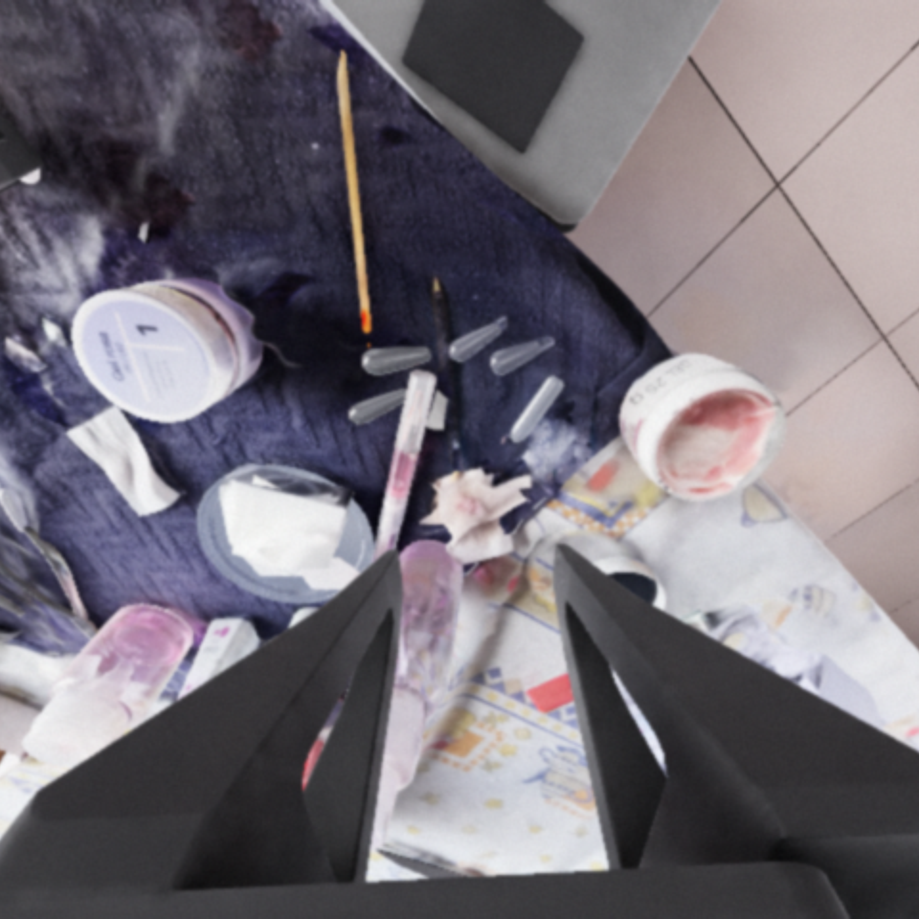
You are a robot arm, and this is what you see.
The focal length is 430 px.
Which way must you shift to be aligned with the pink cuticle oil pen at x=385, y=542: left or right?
Left
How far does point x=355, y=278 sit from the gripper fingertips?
14.8 cm
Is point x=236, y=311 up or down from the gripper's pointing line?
Up
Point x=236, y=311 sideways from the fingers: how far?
10.2 cm to the left
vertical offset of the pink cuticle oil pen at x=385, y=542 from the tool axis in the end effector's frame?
7.8 cm down
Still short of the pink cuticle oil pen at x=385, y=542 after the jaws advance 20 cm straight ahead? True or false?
False
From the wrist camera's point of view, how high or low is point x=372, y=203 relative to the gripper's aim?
9.1 cm up
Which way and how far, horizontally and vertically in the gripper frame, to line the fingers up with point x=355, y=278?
5.3 cm to the left, 6.2 cm up
